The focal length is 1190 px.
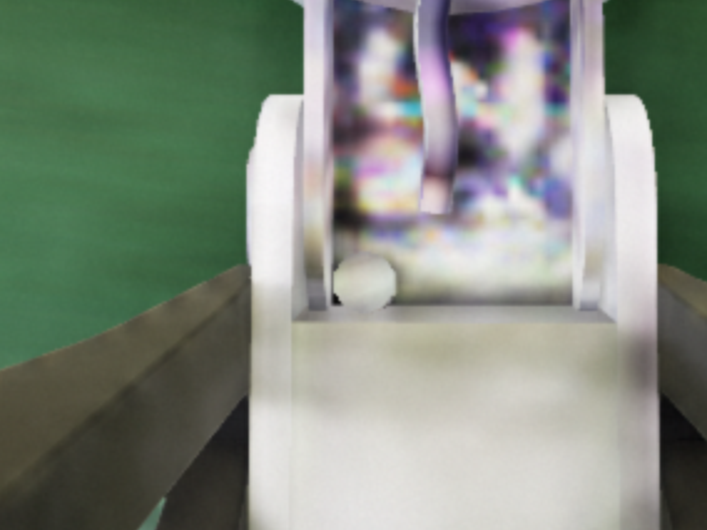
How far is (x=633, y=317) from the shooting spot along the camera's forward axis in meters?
0.11

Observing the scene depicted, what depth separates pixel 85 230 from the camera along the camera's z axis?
159mm

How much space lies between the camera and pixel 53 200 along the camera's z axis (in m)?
0.16

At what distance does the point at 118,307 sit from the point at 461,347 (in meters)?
0.06

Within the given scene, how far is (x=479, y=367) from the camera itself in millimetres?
108

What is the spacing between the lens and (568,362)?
0.11m

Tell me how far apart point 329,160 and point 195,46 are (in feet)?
0.17

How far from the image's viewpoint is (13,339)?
15.7 centimetres

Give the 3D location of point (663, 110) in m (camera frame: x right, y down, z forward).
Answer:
(0.042, -0.021, 0.158)

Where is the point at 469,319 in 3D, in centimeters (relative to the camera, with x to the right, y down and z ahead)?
(1.1, 0.5, 11.0)

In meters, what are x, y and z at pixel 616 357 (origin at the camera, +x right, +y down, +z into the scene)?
(0.024, 0.008, 0.107)

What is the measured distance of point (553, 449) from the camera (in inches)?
4.23

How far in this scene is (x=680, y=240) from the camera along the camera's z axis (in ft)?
0.51

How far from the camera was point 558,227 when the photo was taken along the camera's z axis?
122mm
